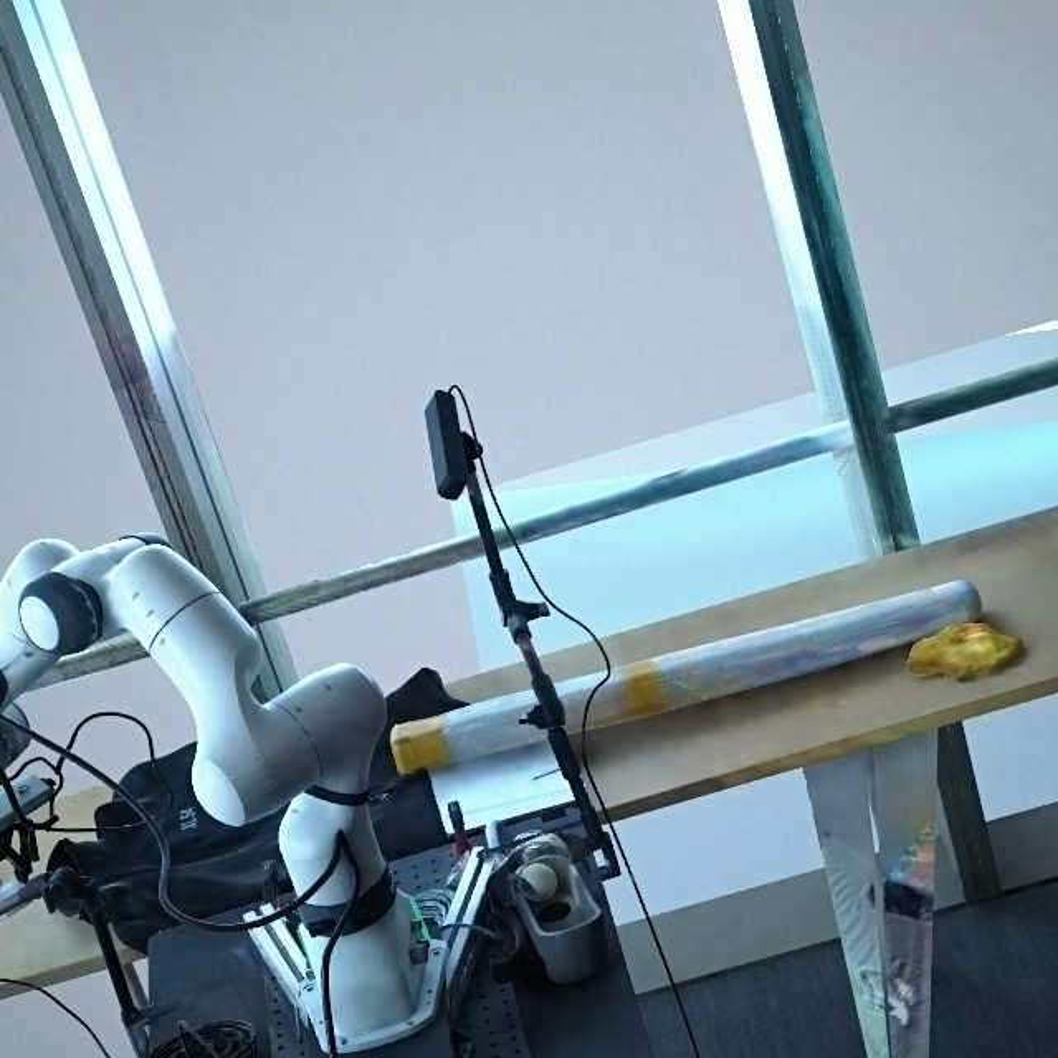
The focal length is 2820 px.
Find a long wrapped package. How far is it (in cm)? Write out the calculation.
Position in the image: (867, 627)
Edges: (773, 628), (786, 677)
Size in the image = √((786 − 773)² + (677 − 628)²) = 51 px
Physical size ≈ 7.3 cm
Depth = focal length × physical size / size in the image = 2820 × 7.3 / 51 = 403.6 cm
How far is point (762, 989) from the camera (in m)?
4.518
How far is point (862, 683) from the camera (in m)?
3.912
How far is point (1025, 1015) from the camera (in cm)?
429.0
